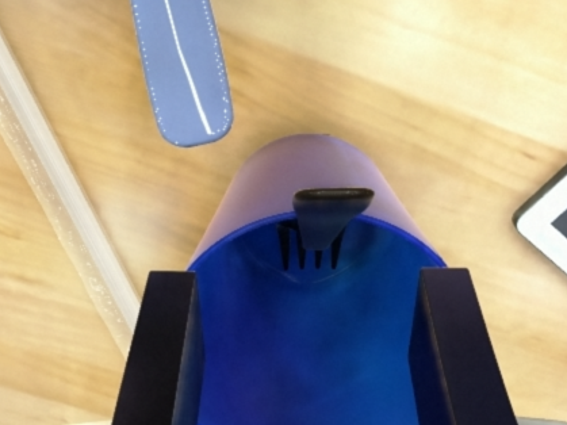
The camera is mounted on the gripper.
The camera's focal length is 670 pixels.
> Pick the nearer of the spot at pixel 351,199 and the clear plastic strip near 54,177. Answer in a sentence.
Depth-wise, of the spot at pixel 351,199 and the clear plastic strip near 54,177, the nearer is the spot at pixel 351,199.
> Distance from camera to the spot at pixel 54,22 minus distance to the black utensil near 310,206: what is it? Answer in a sentence.
From the viewpoint, the spot at pixel 54,22 is farther than the black utensil near 310,206 by approximately 4.7 inches.
> What's the camera's distance to the spot at pixel 196,56? Answer in a sentence.
The distance from the camera to the spot at pixel 196,56 is 5.8 inches.
> What's the depth of the spot at pixel 551,182 in this frame? Answer in a sentence.
The camera is separated from the spot at pixel 551,182 by 10.1 inches.
